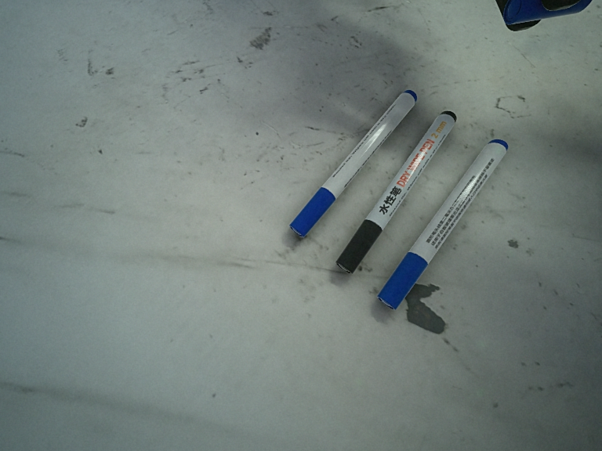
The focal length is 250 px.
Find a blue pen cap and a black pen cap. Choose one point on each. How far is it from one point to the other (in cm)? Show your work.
Blue pen cap: pixel (304, 220), depth ~ 15.8 cm
Black pen cap: pixel (363, 235), depth ~ 15.2 cm
Offset in the image plane ~ 3.8 cm
Depth offset = 15.8 - 15.2 = 0.6 cm
Straight-line distance = sqrt(offset in the image plane**2 + depth offset**2) = sqrt(3.8**2 + 0.6**2) = 3.8 cm
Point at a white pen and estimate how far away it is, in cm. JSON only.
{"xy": [405, 180], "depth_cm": 16.1}
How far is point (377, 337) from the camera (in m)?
0.149
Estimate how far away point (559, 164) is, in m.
0.171
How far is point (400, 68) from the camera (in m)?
0.203
